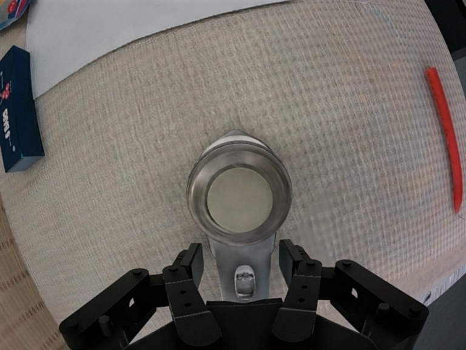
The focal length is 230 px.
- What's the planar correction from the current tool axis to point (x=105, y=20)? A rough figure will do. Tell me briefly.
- It's 15 cm left and 23 cm up.
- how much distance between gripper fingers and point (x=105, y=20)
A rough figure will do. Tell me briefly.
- 28 cm.
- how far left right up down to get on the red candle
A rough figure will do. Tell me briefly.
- Go 27 cm right and 8 cm up.
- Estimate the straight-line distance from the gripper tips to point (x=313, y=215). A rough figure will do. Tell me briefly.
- That's about 10 cm.
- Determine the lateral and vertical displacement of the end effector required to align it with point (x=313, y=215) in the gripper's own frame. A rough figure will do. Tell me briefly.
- Shift 7 cm right and 1 cm up.
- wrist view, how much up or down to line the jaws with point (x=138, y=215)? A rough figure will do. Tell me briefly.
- That's 1 cm up, gripper frame.
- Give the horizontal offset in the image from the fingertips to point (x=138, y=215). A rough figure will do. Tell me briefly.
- 10 cm left, more or less.
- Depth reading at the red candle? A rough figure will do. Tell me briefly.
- I'd say 19 cm.
